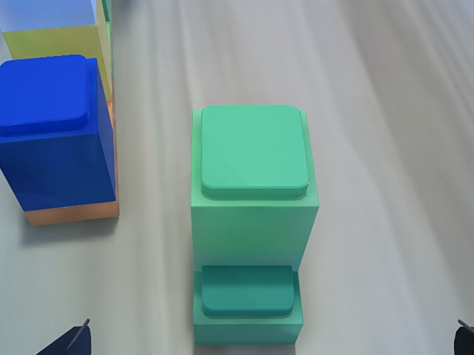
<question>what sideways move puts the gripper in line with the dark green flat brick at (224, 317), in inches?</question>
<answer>0.2 in to the left</answer>
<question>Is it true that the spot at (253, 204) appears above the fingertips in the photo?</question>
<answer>Yes</answer>
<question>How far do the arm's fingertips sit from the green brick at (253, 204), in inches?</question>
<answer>About 2.1 in</answer>
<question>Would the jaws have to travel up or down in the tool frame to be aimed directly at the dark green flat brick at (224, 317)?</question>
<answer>Down</answer>
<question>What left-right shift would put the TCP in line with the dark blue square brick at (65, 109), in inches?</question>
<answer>2.0 in to the left</answer>
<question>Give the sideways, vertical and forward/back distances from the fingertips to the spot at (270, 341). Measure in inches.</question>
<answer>0.4 in to the right, then 1.9 in down, then 3.0 in forward</answer>
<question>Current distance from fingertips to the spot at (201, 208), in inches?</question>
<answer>About 2.1 in</answer>
